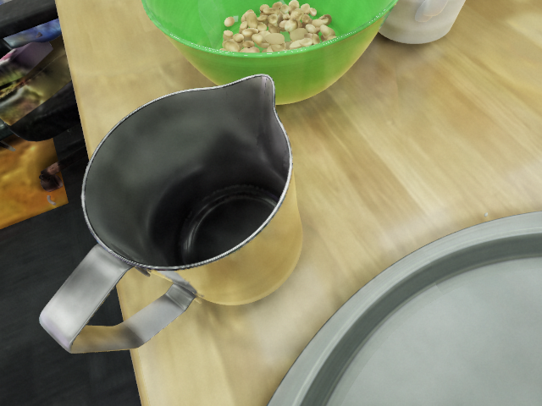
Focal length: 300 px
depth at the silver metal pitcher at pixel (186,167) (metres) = 0.151
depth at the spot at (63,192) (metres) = 1.127
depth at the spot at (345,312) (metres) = 0.142
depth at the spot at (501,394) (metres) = 0.131
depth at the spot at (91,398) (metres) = 0.811
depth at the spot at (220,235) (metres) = 0.176
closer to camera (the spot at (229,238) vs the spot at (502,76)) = spot at (229,238)
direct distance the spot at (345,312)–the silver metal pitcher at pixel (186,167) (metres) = 0.104
